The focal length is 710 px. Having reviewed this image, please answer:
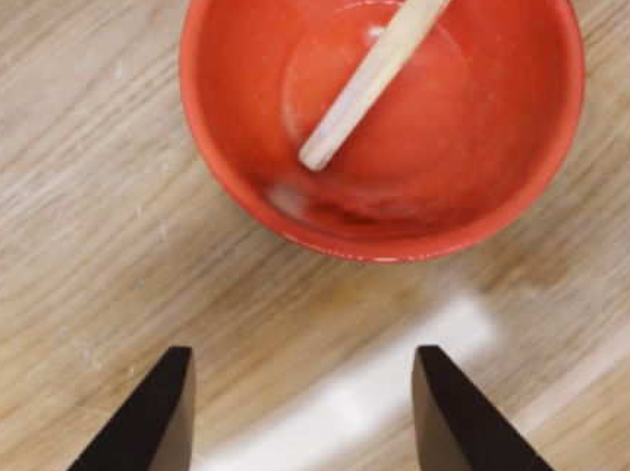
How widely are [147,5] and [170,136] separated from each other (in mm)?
70

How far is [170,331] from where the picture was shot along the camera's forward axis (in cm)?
32.1

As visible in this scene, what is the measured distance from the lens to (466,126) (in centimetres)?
31.4

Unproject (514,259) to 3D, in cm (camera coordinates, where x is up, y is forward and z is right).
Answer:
(-1.2, 31.7, 9.1)

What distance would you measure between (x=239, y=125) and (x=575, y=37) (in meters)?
0.145

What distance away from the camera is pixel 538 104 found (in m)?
0.285

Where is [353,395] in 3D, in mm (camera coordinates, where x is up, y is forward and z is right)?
(-72, 316, 18)

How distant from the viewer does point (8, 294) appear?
0.326m

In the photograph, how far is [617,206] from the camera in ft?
1.039

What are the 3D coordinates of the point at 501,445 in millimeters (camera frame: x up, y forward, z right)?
(-32, 101, 28)

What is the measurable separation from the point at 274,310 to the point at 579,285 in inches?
5.52

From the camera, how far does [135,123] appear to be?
1.081 feet

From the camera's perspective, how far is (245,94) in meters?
0.306

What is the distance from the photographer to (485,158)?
0.991 feet

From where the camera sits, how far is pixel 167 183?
327mm

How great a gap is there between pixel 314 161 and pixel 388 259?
6.5cm
